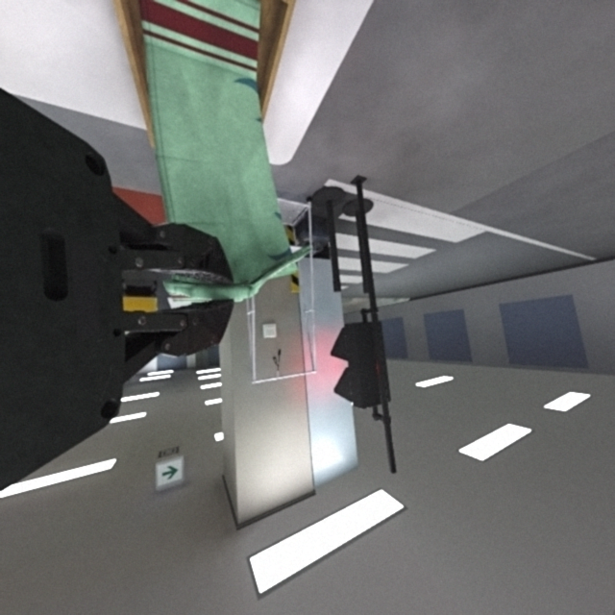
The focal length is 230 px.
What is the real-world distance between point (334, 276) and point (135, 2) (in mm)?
1740

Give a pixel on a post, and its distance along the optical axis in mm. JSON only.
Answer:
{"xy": [333, 239], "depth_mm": 2003}

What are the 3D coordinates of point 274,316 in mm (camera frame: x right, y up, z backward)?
(-316, -87, -2178)

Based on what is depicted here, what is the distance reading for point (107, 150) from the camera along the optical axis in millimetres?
1416

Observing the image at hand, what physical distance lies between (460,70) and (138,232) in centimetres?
175.1

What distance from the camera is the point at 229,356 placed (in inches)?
80.41

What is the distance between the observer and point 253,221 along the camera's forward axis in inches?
11.96

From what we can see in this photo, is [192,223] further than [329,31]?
No

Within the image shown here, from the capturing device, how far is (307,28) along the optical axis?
0.335 meters

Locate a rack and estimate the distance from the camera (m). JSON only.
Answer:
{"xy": [258, 381], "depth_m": 1.791}

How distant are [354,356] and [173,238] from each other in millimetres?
1730

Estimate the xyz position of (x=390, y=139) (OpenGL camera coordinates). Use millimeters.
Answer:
(550, 1110, -1513)

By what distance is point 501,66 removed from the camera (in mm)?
1131

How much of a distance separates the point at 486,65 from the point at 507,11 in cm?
20.5

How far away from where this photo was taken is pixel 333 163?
1.685 metres

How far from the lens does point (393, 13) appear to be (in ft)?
2.981

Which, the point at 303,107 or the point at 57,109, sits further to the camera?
the point at 57,109

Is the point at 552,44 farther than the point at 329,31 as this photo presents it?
Yes

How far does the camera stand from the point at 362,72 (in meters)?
1.106
